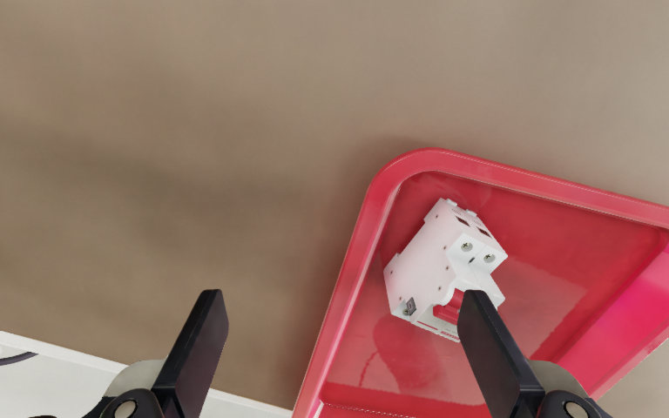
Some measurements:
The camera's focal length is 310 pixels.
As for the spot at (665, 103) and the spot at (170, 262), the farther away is the spot at (170, 262).
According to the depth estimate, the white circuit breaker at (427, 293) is 0.19 m from the camera.
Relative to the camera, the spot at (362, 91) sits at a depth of 0.19 m.
